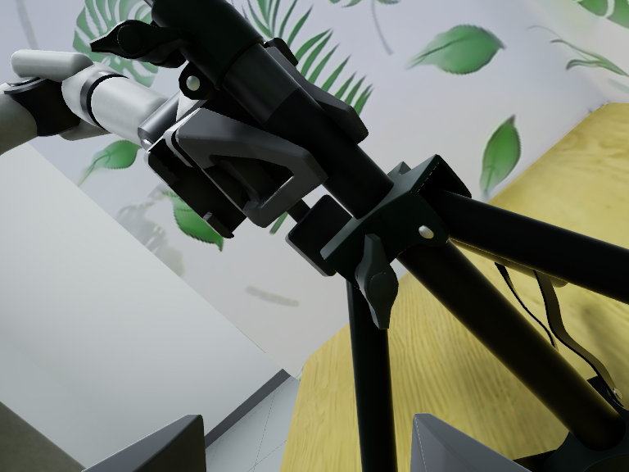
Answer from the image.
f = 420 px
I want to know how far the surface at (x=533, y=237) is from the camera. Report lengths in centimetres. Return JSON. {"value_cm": 13.9}
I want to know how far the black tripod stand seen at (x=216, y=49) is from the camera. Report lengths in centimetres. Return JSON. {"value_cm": 15.6}
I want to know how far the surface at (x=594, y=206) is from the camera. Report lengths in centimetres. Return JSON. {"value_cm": 42.4}
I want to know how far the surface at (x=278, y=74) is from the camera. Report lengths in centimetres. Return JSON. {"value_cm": 16.2}
